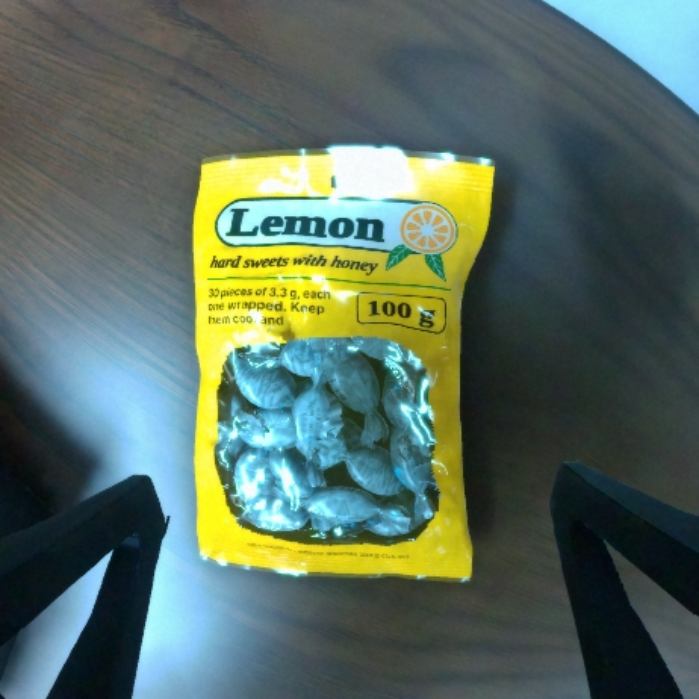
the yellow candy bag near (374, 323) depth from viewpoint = 154 millimeters
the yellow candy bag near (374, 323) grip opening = 91 millimeters
